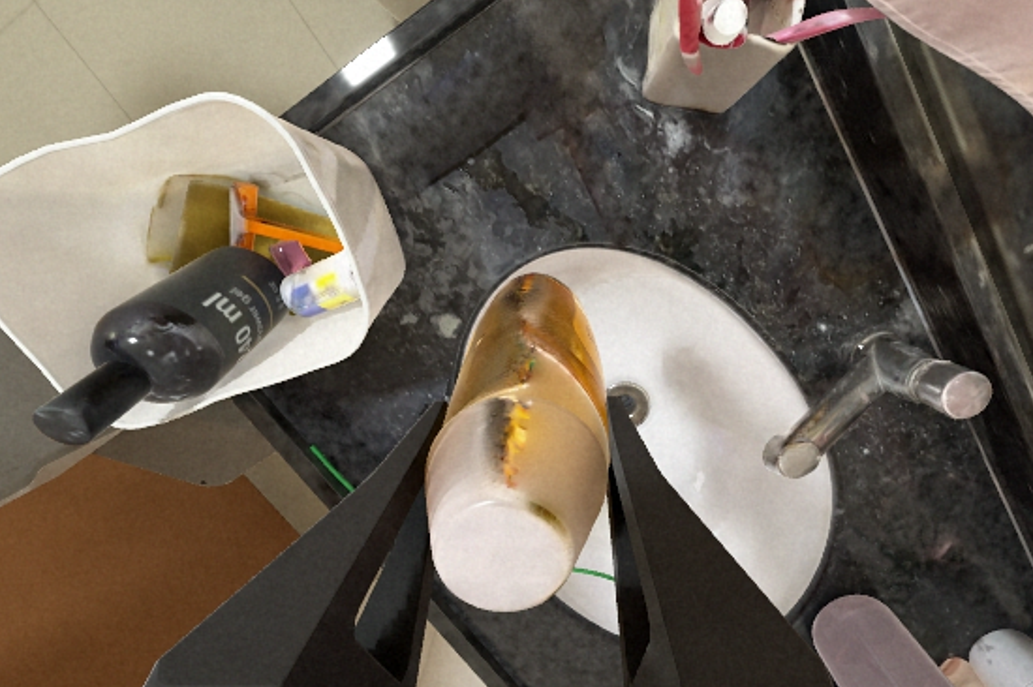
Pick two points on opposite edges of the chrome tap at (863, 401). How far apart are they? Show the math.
Real size: about 12.2 cm
Edges: (792, 478), (913, 347)
Size in the image = sqrt((913 - 792)^2 + (478 - 347)^2) = 178 px
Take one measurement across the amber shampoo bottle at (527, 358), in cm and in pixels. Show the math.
Real size: about 4.1 cm
Edges: (469, 342), (604, 380)
Size in the image = sqrt((604 - 469)^2 + (380 - 342)^2) = 140 px
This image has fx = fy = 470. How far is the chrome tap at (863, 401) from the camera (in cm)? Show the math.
Depth = focal length * real size / size in the image = 470 * 12.2 / 178 = 32.2 cm
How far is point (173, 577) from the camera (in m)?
1.077
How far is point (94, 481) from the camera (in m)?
1.044
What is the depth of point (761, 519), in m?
0.494
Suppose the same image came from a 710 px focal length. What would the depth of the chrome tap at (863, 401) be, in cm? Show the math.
Depth = focal length * real size / size in the image = 710 * 12.2 / 178 = 48.7 cm
